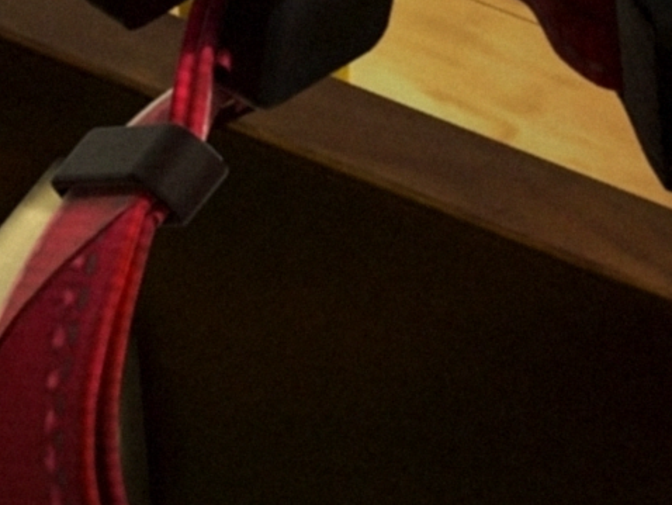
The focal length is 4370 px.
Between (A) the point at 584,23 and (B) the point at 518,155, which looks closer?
(A) the point at 584,23

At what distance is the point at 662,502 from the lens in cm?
63.2

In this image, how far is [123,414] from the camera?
67.8 centimetres

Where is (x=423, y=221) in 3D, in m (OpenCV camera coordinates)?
(0.012, -0.004, 0.615)

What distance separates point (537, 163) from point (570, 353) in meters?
0.027

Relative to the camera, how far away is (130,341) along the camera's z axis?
0.670 meters

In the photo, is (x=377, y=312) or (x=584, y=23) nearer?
(x=584, y=23)

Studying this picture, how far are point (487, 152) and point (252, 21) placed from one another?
0.607 feet

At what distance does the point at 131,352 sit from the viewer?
0.672 m

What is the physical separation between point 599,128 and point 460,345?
1.312m

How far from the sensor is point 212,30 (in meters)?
0.441

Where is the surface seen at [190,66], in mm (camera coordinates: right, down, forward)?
(-15, -19, 441)

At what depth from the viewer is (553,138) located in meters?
1.934

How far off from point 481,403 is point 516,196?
0.039m

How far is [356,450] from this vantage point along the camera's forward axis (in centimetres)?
66.2

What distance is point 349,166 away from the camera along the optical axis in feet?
2.026

